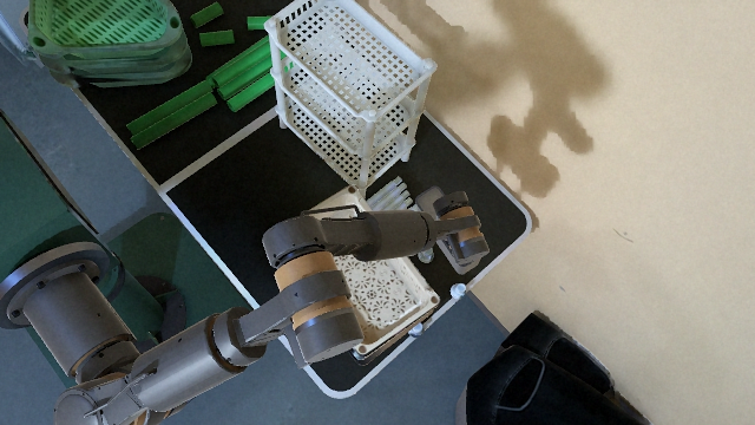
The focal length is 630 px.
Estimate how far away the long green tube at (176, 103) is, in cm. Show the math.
True size ≈ 20.5 cm
Opposite edges: (129, 130), (209, 85)
Size in pixels = √((209 − 129)² + (130 − 85)²) = 92 px
Distance = focal length × true size ÷ size in pixels = 630 × 20.5 ÷ 92 = 140.4 cm
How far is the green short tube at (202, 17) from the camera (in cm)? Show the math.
True size ≈ 8.1 cm
Opposite edges: (192, 23), (220, 7)
Size in pixels = √((220 − 192)² + (23 − 7)²) = 32 px
Distance = focal length × true size ÷ size in pixels = 630 × 8.1 ÷ 32 = 159.5 cm
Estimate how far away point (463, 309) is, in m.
2.104
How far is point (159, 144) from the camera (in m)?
1.418
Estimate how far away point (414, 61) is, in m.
1.157
